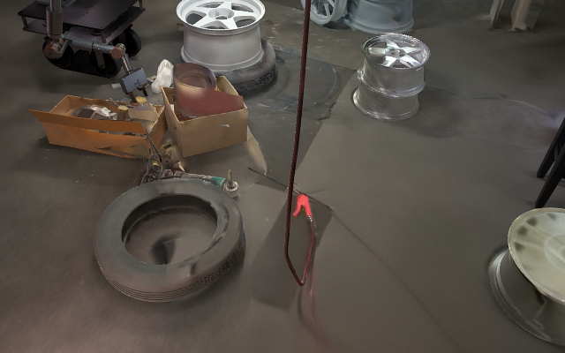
If I'm looking through this camera, how far away is the chrome wheel at [380, 78]?
a) 2.74 m b) 4.36 m
a)
If I'm looking through this camera, how far away is the black tyre at [229, 215]?
a) 0.86 m b) 0.55 m c) 1.35 m d) 2.12 m
d)
If I'm looking through this camera, how far away is the brown sandpaper roll at [191, 100]?
a) 2.48 m b) 6.15 m c) 3.91 m d) 1.58 m
a)
If I'm looking through this camera, how far away is the cardboard box at [59, 128]?
a) 2.52 m b) 5.52 m
a)
